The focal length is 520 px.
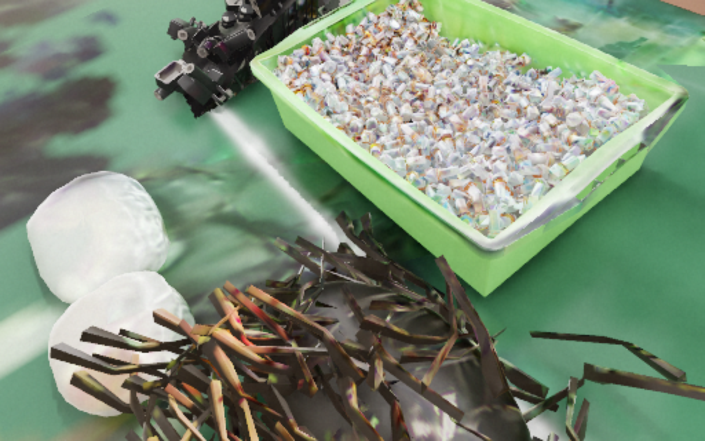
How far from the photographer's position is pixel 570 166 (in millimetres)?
480

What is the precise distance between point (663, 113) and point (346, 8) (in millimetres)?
424

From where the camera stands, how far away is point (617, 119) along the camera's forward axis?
0.510 meters

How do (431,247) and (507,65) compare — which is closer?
(431,247)

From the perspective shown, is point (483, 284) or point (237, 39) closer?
point (483, 284)

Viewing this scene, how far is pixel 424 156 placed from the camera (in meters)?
0.529

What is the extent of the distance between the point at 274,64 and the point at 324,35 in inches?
3.24

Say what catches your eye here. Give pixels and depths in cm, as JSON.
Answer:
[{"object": "green plastic bin", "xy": [423, 221], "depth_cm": 52.9}]

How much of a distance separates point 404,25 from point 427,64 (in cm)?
8.7

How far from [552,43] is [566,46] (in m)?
0.019

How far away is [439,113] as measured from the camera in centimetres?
58.9

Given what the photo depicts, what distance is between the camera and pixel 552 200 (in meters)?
0.454

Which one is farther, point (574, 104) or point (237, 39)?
point (237, 39)

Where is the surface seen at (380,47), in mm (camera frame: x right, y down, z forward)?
(38, -232, 699)

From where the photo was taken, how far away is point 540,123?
1.803ft

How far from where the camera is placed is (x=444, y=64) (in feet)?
2.100

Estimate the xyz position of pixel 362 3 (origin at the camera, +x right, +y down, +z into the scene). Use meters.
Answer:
(0.014, -0.302, 0.725)

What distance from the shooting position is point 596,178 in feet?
1.530
